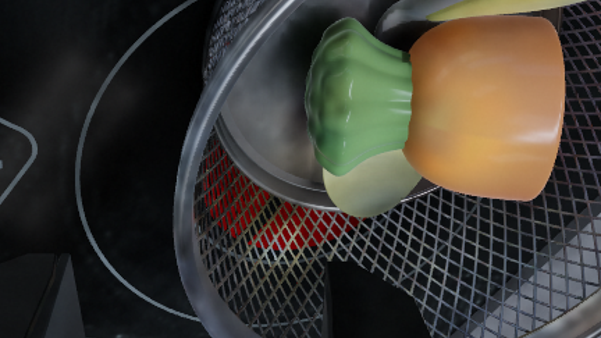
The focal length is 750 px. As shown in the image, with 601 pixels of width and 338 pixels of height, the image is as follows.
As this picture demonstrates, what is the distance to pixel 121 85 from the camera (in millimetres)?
157

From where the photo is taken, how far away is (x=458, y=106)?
0.136 metres

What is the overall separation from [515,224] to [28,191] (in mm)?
132

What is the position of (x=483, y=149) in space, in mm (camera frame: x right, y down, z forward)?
(33, -4, 138)

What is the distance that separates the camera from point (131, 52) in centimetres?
15.3

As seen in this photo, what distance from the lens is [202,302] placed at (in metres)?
0.125

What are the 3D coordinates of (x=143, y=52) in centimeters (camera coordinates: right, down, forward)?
(-3.3, -2.4, 15.4)

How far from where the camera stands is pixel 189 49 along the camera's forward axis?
0.156 metres

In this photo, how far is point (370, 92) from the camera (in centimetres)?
14.0

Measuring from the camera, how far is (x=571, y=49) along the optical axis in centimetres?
18.5

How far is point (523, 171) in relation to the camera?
0.458 feet
